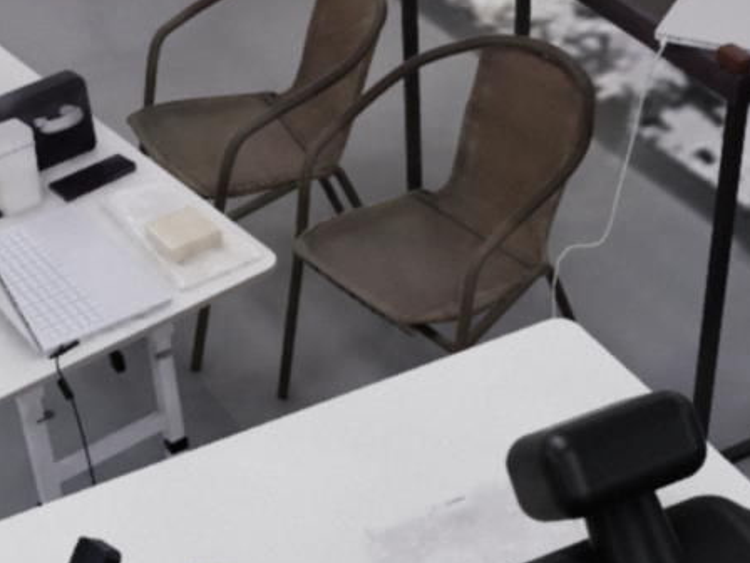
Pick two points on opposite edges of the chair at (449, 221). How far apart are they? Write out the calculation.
Real size: about 52.3 cm
Endpoints: (296, 206), (548, 232)
Size in the image = sqrt((548 - 296)^2 + (232 - 206)^2) = 253 px
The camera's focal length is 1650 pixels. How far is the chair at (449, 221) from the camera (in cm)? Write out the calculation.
Distance from the camera = focal length * real size / size in the image = 1650 * 52.3 / 253 = 341.1 cm
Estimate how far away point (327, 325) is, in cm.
385.1
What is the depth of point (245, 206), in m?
3.540
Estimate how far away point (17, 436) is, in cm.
358.6
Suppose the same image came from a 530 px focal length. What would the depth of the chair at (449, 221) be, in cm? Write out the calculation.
Distance from the camera = focal length * real size / size in the image = 530 * 52.3 / 253 = 109.6 cm
